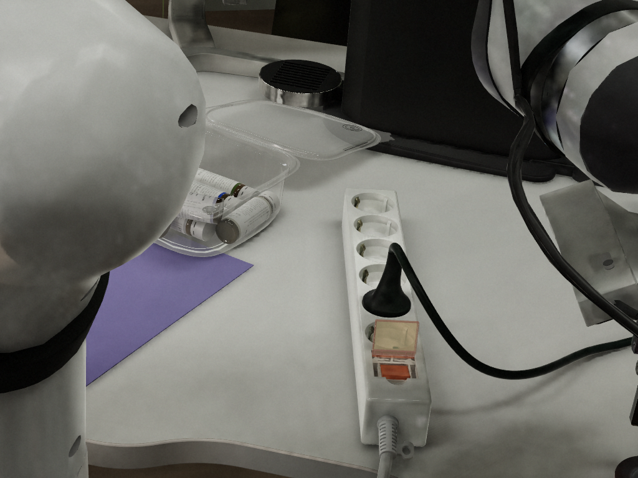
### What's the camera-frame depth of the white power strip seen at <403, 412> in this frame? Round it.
0.98 m

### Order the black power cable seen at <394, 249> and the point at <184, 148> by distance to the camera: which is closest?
The point at <184, 148>

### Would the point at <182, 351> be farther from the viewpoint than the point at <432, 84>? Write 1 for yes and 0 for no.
0

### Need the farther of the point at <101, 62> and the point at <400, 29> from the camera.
The point at <400, 29>

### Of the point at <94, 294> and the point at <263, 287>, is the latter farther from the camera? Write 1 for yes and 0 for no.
1

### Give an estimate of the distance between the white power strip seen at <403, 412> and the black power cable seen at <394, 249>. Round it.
0.13 m

